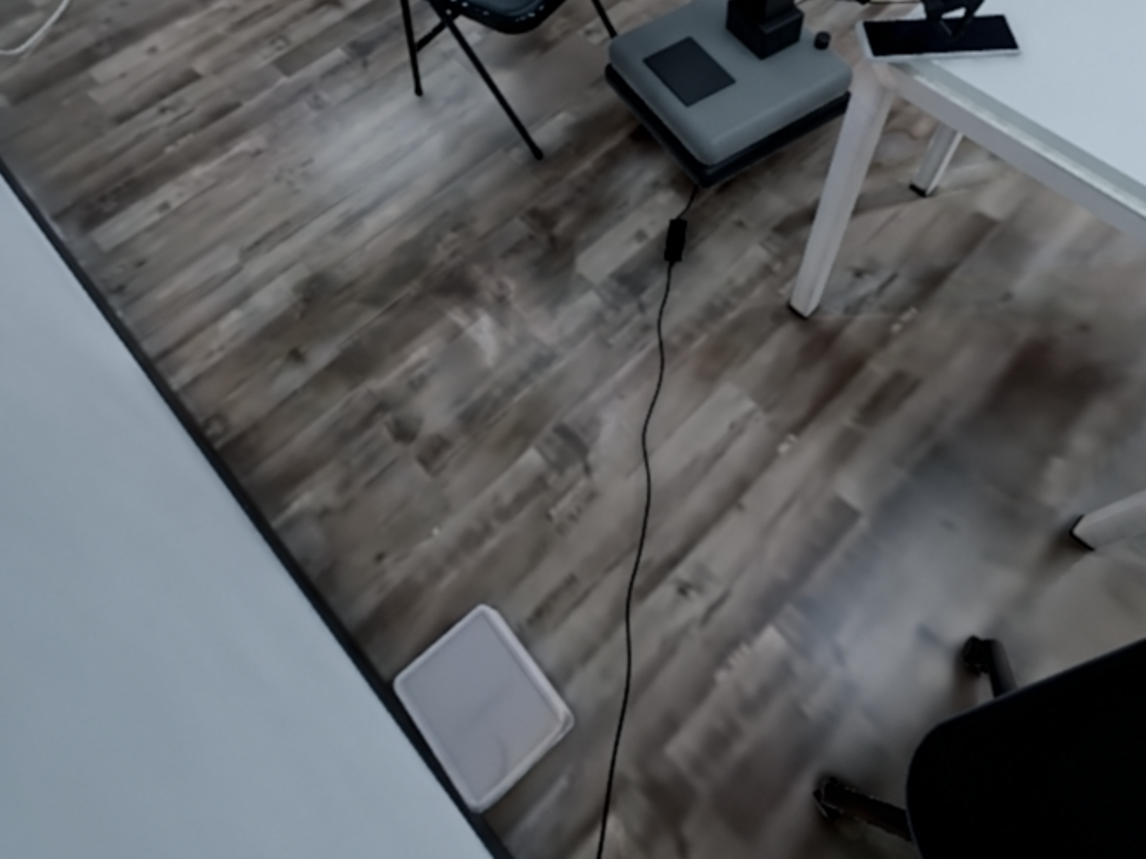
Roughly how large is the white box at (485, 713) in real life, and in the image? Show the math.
True size ≈ 26.5 cm
Edges: (434, 643), (527, 770)
Apparent size = √((527 − 434)² + (770 − 643)²) = 157 px
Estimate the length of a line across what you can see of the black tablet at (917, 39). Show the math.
True size ≈ 21.7 cm
Edges: (860, 42), (1019, 34)
Apparent size = √((1019 − 860)² + (42 − 34)²) = 159 px
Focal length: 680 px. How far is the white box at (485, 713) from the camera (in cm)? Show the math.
Distance from the camera = focal length × true size ÷ apparent size = 680 × 26.5 ÷ 157 = 114.8 cm
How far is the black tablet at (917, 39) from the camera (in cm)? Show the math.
Distance from the camera = focal length × true size ÷ apparent size = 680 × 21.7 ÷ 159 = 92.8 cm
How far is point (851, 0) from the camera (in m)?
2.10
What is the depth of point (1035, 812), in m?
0.78
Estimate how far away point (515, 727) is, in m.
1.17
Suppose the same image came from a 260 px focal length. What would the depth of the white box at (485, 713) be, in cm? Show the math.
Distance from the camera = focal length × true size ÷ apparent size = 260 × 26.5 ÷ 157 = 43.9 cm
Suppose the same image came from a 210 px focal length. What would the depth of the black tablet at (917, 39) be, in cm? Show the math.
Distance from the camera = focal length × true size ÷ apparent size = 210 × 21.7 ÷ 159 = 28.7 cm
